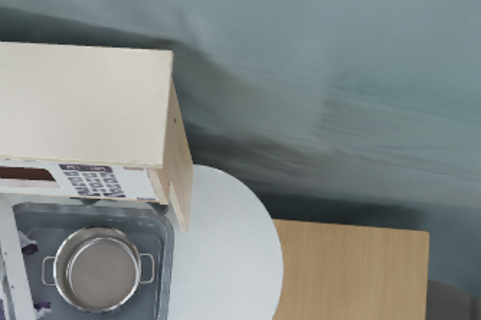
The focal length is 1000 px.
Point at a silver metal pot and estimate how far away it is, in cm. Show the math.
Position in the image: (98, 258)
Edges: (63, 242), (134, 298)
Span in the image = sqrt((134 - 63)^2 + (298 - 242)^2) = 90 px
Real span ≈ 12.4 cm
Distance from the camera = focal length * real span / span in the image = 1000 * 12.4 / 90 = 137.8 cm
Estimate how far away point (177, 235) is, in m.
1.364
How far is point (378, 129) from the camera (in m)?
1.178
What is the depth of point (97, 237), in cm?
142.3
